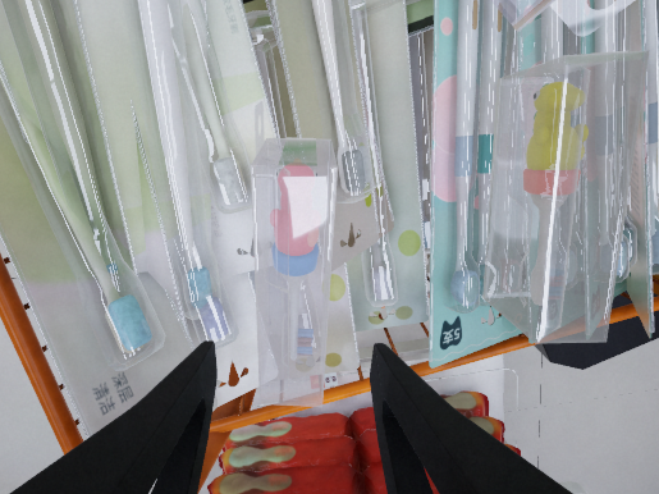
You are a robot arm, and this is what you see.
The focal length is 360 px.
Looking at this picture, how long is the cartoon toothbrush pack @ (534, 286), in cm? About 12.0cm
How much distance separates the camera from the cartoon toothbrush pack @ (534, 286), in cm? About 16.2cm
